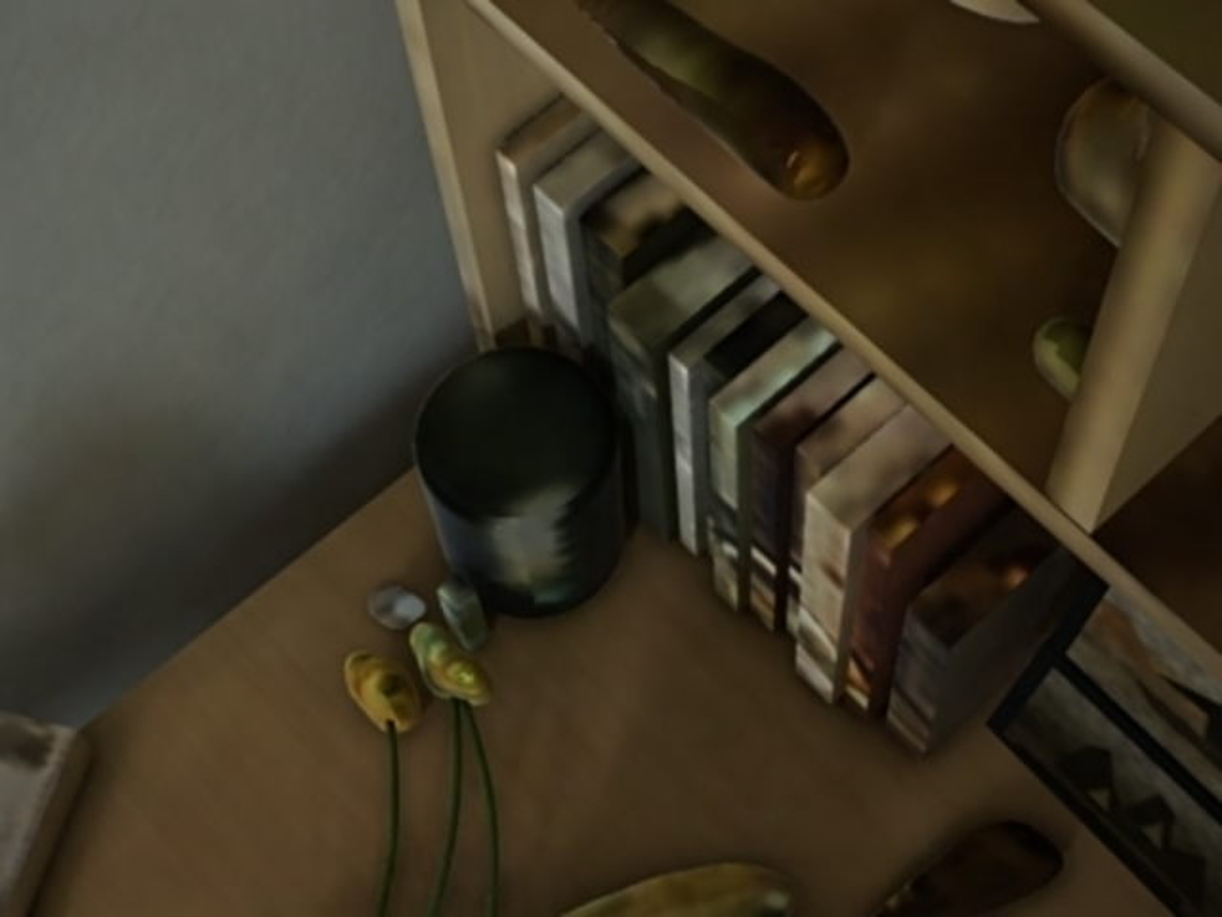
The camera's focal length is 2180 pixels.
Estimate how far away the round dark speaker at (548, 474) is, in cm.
119.5
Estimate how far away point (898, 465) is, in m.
1.047
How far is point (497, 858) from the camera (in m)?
1.188
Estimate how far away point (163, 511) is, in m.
1.342
